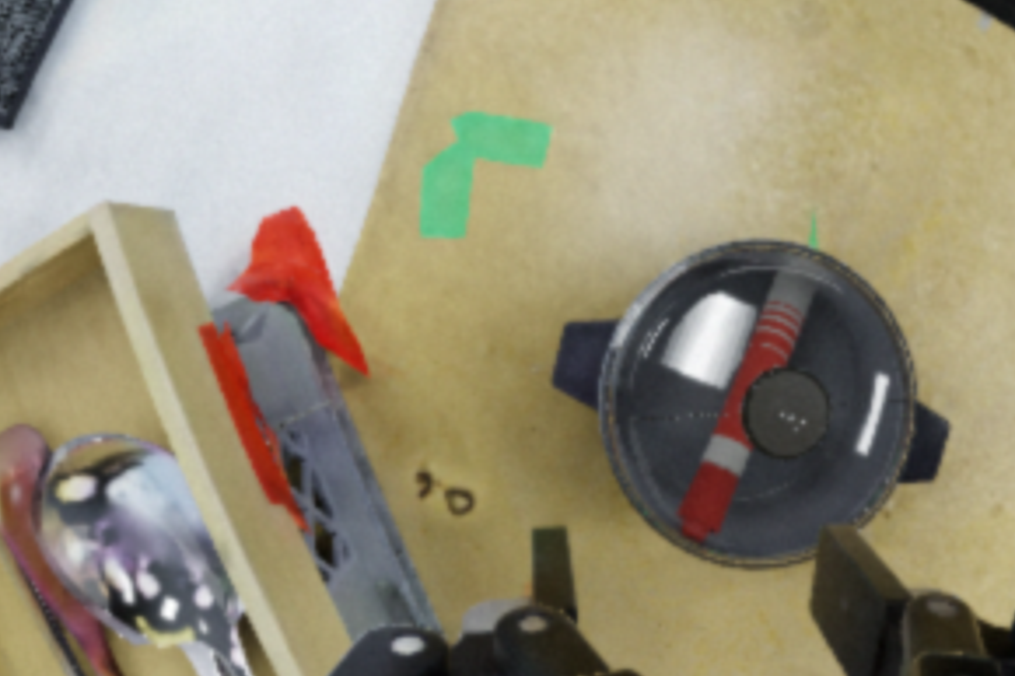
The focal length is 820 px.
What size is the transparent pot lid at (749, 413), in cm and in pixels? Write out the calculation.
Actual span: about 12.0 cm
Opposite edges: (644, 519), (874, 289)
Apparent span = sqrt((874 - 644)^2 + (519 - 289)^2) = 325 px
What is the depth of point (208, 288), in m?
0.361
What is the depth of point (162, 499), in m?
0.233
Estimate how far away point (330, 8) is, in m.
0.329
